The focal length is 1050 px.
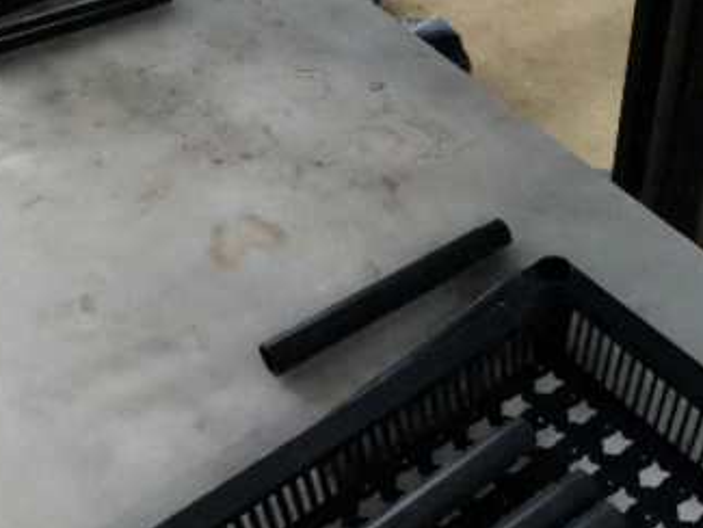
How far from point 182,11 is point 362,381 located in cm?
33.8

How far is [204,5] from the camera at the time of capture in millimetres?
710

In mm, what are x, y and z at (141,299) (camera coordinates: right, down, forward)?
(-103, 18, 524)

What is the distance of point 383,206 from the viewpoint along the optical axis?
21.97 inches

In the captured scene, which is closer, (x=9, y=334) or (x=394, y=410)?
(x=394, y=410)

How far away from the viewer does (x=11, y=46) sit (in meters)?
0.675

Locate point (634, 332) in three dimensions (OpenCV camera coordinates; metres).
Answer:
(0.118, 0.028, 0.427)

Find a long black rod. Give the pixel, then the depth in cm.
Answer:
(14, 3), 70.6 cm

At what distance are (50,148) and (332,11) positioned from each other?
20.3 centimetres

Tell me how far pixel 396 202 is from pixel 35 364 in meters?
0.199

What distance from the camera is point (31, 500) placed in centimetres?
44.7

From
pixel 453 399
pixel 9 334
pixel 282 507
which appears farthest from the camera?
pixel 9 334

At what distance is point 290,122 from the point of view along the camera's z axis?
615 mm

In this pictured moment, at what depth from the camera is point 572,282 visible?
1.474 feet

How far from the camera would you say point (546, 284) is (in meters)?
0.450

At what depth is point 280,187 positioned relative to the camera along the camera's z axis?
576 mm

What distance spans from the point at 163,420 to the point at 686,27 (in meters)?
0.528
